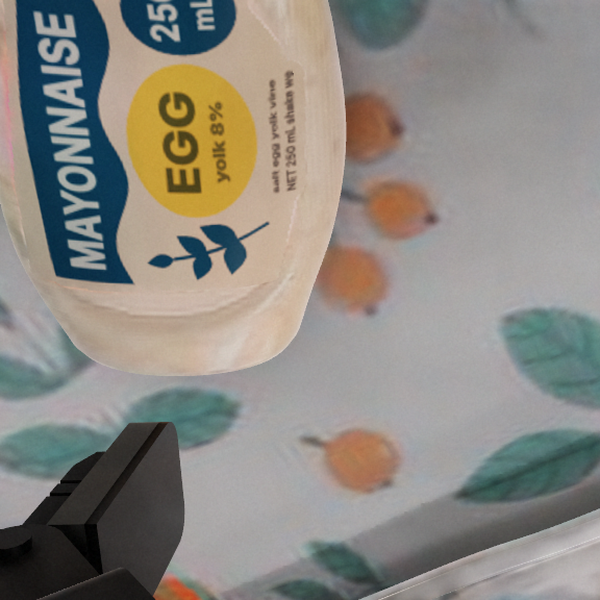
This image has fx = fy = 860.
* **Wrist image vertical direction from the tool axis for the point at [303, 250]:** up
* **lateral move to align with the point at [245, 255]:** 1.4 inches left
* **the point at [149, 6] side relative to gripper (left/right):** left
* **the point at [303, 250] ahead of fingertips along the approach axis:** 1.3 inches
